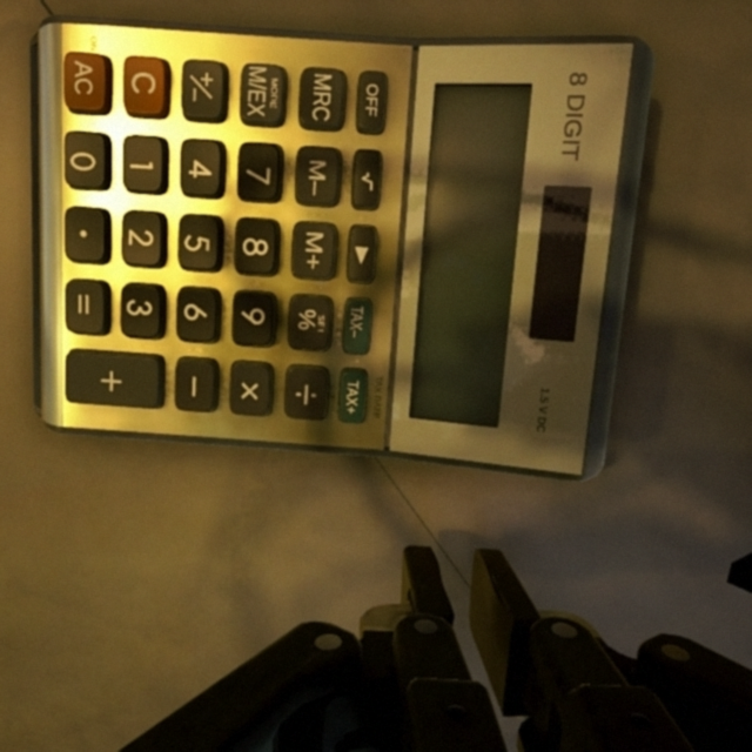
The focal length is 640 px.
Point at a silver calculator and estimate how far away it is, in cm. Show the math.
Position in the image: (277, 216)
Edges: (31, 237), (629, 259)
Size in pixels = sqrt((629 - 31)^2 + (259 - 237)^2) = 598 px
Physical size ≈ 14.5 cm
Distance from the camera = focal length * physical size / size in pixels = 640 * 14.5 / 598 = 15.5 cm
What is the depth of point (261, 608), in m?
0.19
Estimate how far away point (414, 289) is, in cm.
15.7
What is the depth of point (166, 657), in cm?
18.8
